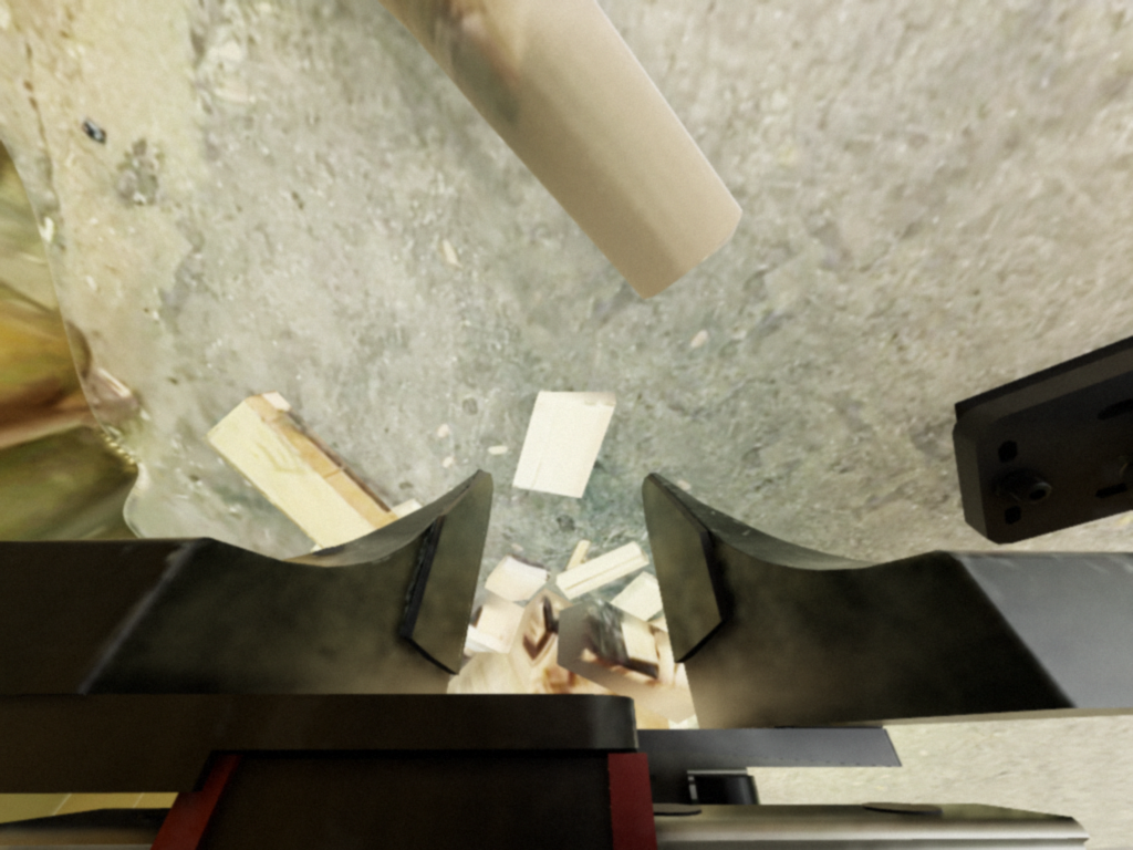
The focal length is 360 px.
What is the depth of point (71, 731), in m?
0.02
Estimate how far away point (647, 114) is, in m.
0.09
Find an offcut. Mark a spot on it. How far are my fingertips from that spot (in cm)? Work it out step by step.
Where the fingertips would meet: at (566, 471), depth ≈ 14.3 cm
Offcut: at (586, 415), depth ≈ 15.1 cm
Forward = object depth - fingertip depth = 15.1 - 14.3 = 0.8 cm
Right of the fingertips ≈ 0.9 cm
Down from the fingertips ≈ -2.2 cm
Total distance = sqrt(forward^2 + right^2 + down^2) = sqrt(0.8^2 + 0.9^2 + (-2.2)^2) = 2.5 cm
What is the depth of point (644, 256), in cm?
10.8
